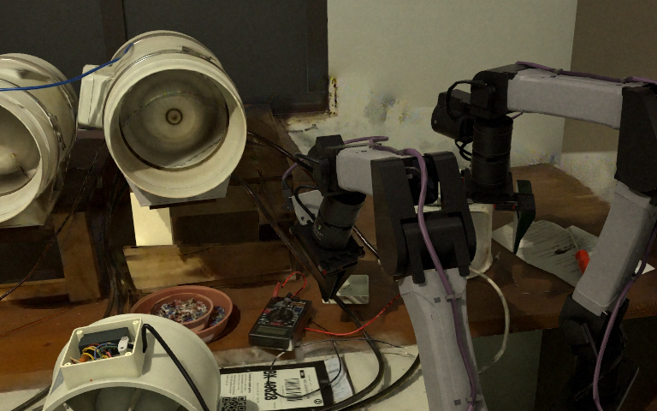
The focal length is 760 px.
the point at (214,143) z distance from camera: 3.9 feet
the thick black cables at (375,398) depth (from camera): 3.6 feet
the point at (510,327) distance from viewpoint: 4.2 feet
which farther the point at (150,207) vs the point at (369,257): the point at (369,257)
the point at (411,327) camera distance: 4.1 feet
